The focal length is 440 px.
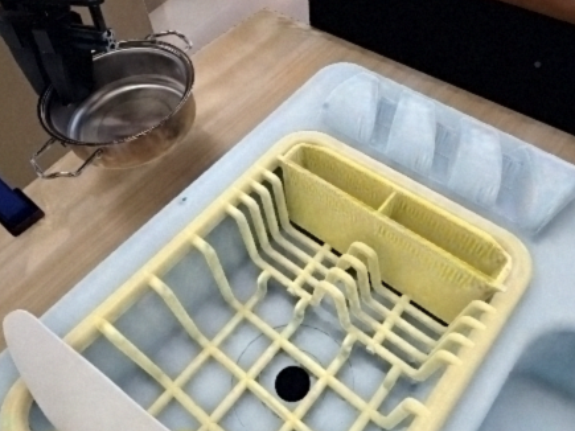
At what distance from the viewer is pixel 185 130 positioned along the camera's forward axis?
293mm

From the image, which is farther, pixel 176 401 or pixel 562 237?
pixel 176 401

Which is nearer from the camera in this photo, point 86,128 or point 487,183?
point 487,183

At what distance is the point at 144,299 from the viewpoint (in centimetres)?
20.4

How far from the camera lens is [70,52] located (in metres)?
0.28

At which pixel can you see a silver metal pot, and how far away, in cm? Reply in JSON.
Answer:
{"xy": [124, 126], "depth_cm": 31.3}

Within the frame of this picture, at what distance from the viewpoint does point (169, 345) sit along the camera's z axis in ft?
0.75

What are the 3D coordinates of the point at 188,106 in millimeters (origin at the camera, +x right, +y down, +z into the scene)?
(-64, -70, 292)

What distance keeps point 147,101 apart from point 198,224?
0.16 meters

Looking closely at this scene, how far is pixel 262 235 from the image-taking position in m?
0.22

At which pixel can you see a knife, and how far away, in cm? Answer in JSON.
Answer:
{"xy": [33, 345], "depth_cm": 16.1}

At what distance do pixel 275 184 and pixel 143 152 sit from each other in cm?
10.9

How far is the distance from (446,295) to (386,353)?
0.123ft

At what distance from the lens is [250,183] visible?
211 mm

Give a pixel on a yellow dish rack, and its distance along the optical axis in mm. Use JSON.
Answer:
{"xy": [428, 230], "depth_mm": 201}

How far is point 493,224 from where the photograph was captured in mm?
187

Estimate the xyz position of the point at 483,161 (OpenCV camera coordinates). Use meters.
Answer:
(0.085, -0.023, 0.192)

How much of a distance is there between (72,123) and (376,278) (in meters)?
0.24

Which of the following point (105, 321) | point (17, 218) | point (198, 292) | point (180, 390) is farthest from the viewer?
point (17, 218)

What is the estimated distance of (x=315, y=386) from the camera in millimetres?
204
